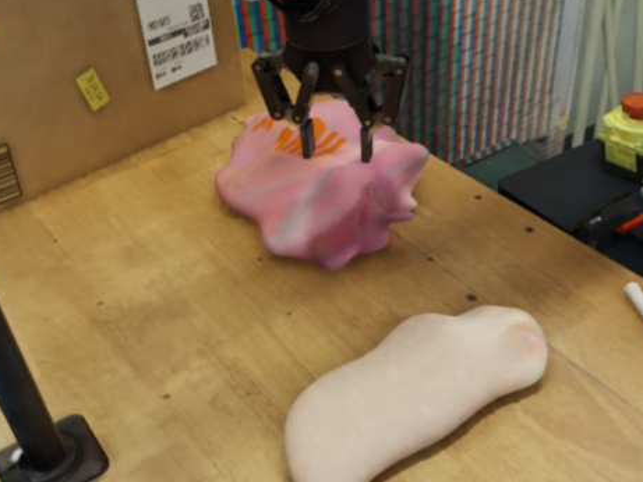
<question>Determine whether the spot at pixel 557,39 or the emergency stop button near 640,155 is closer to the camera.</question>
<answer>The emergency stop button near 640,155.</answer>
<question>Camera-to-spot at pixel 424,70 range (centimetres)?</question>
<answer>181.2 cm.</answer>
<question>Which is the more faraway one, the spot at pixel 625,454 or the spot at pixel 82,337?</question>
<answer>The spot at pixel 82,337.</answer>
<question>Estimate the distance from the camera to the spot at pixel 46,445. (Unit: centimetres)</question>
<answer>56.1 cm.</answer>
<question>How far away from the viewer does the spot at pixel 32,456 sit (centimetres)?</question>
<answer>56.2 cm.</answer>
